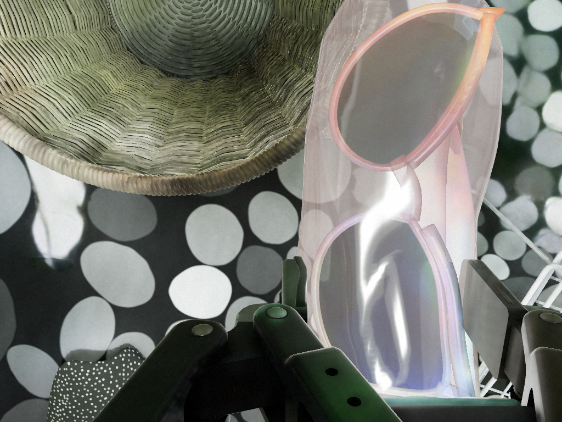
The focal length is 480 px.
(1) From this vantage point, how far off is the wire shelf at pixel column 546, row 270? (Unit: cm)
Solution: 43.6
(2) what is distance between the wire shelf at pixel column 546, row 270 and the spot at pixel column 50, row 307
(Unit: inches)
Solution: 22.7
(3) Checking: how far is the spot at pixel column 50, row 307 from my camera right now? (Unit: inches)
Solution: 24.4
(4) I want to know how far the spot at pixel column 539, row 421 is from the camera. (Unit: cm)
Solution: 8.3
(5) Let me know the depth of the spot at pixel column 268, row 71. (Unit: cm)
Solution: 44.1
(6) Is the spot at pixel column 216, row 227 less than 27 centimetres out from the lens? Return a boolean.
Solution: false
